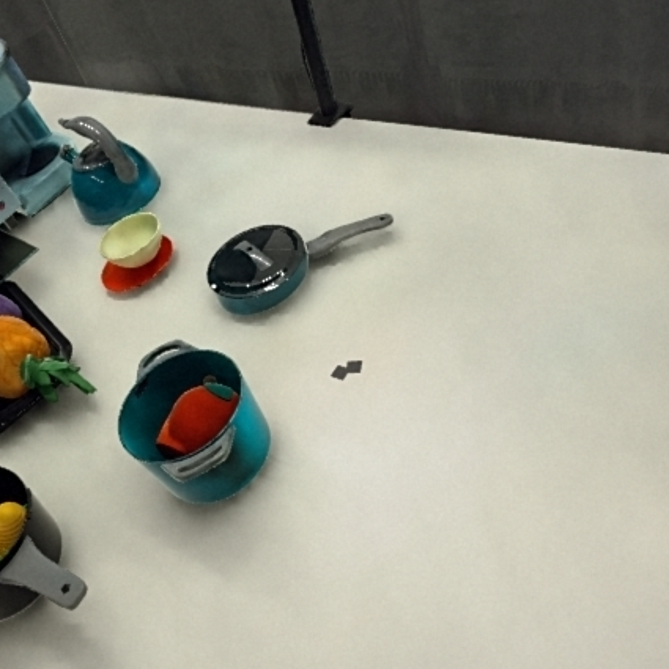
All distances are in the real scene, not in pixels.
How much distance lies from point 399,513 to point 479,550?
0.217ft

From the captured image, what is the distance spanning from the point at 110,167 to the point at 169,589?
22.78 inches

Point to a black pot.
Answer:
[32, 565]

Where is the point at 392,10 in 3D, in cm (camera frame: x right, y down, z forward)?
(10.9, -62.2, 133.4)

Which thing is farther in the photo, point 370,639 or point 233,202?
point 233,202

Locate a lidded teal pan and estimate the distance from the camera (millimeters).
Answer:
(276, 247), 734 millimeters

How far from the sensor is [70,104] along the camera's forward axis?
1242 millimetres

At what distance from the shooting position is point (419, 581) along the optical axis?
19.55 inches

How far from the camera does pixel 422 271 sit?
2.297ft

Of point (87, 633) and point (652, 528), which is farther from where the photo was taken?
point (87, 633)

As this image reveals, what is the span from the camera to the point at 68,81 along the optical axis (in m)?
2.109

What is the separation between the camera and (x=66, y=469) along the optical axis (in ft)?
2.163

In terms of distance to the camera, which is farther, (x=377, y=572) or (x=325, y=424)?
(x=325, y=424)

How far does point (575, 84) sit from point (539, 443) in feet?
3.089

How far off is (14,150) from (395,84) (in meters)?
0.792

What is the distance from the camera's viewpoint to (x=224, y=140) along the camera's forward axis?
987 millimetres

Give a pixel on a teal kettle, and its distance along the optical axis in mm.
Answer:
(96, 203), 907 mm

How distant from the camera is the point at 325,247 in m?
0.733

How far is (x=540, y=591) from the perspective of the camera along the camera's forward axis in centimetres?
47.1

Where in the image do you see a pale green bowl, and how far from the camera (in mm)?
(125, 251), 850 mm

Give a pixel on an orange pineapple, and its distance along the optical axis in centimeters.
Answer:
[0, 369], 69.1 centimeters

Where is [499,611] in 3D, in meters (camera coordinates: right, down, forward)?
(0.111, 0.187, 0.469)

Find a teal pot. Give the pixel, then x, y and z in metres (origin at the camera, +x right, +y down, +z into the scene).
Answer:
(186,364), at (-0.134, 0.027, 0.609)
